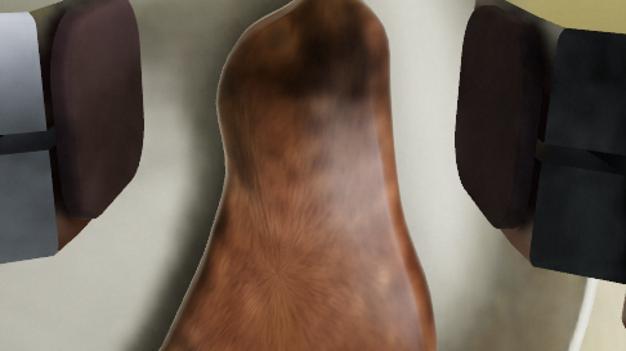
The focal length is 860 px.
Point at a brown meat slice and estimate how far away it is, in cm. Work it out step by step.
Pixel: (272, 350)
Edges: (211, 232), (431, 295)
Size in pixels = √((431 - 211)² + (295 - 232)²) = 229 px
Real size ≈ 5.4 cm
Depth = focal length · real size / size in pixels = 860 · 5.4 / 229 = 20.3 cm
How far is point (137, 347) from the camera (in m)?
0.22
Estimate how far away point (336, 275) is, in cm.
19.9
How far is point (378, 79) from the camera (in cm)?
19.2
